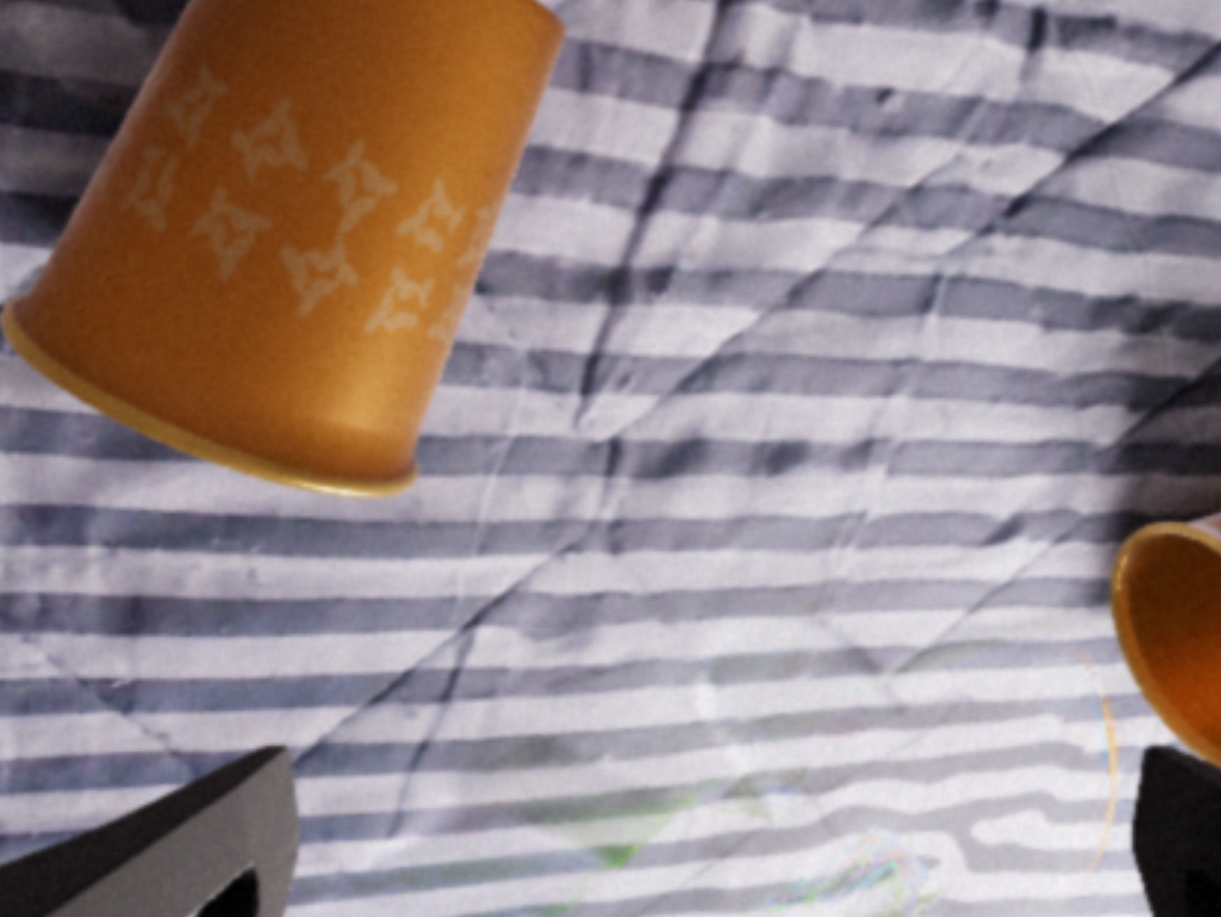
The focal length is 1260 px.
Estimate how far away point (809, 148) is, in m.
0.269
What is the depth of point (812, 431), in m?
0.302
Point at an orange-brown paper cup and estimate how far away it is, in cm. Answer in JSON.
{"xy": [352, 181], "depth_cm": 18.3}
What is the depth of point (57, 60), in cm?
21.9
